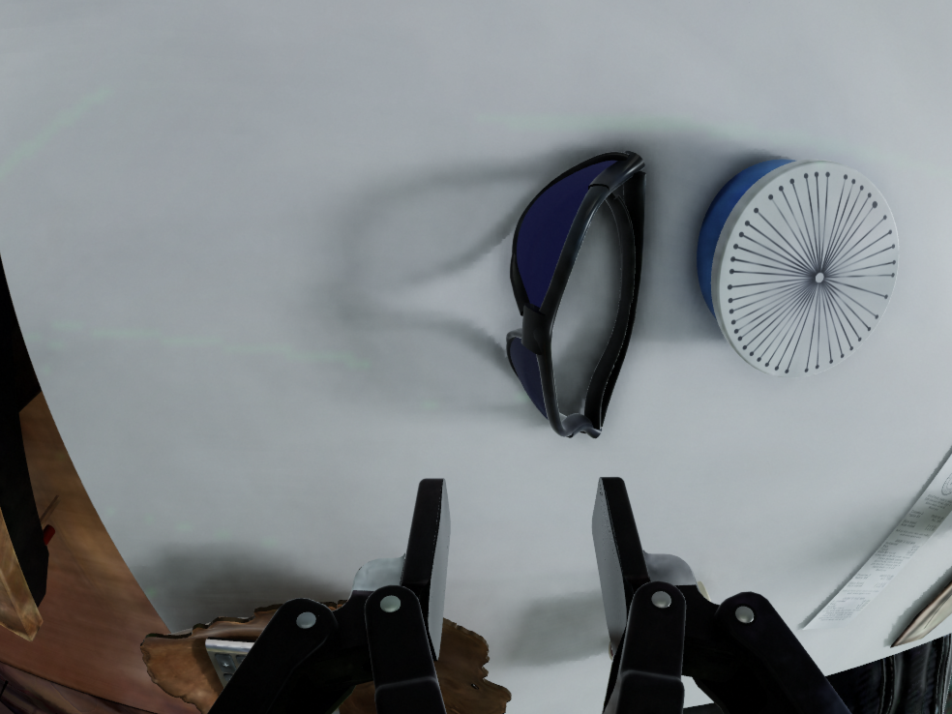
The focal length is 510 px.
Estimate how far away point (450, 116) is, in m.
0.180
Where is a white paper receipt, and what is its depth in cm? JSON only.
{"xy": [861, 595], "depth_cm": 40.3}
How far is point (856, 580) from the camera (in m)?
0.385
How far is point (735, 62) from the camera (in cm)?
16.8
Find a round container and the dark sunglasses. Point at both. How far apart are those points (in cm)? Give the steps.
Round container: at (775, 295), depth ≈ 19.5 cm
Dark sunglasses: at (533, 273), depth ≈ 19.4 cm
Difference in the image plane ≈ 10.5 cm
Depth difference = 19.5 - 19.4 = 0.1 cm
Distance = √(difference in the image plane² + depth difference²) = √(10.5² + 0.1²) = 10.5 cm
